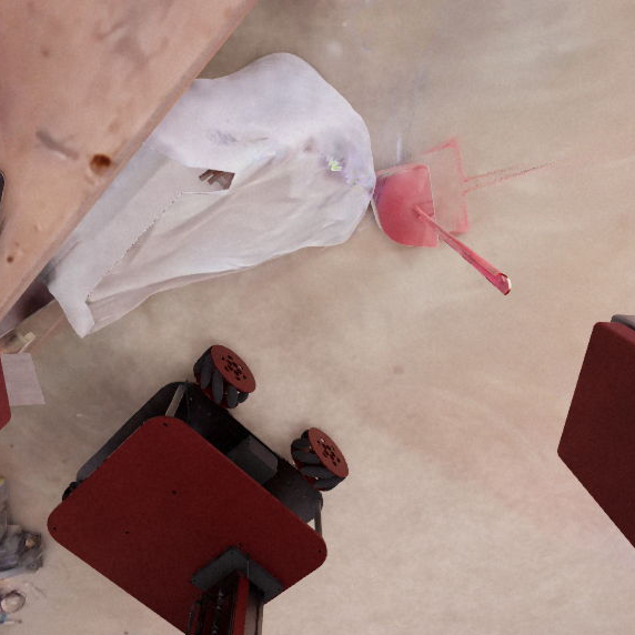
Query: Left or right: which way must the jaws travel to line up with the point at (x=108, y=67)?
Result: It's left for the point at (x=108, y=67).
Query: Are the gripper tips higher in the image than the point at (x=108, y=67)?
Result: No.
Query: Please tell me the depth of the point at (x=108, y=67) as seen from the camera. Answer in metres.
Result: Its depth is about 0.419 meters.
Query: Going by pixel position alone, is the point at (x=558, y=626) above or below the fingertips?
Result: In the shot, the point at (x=558, y=626) is below the fingertips.
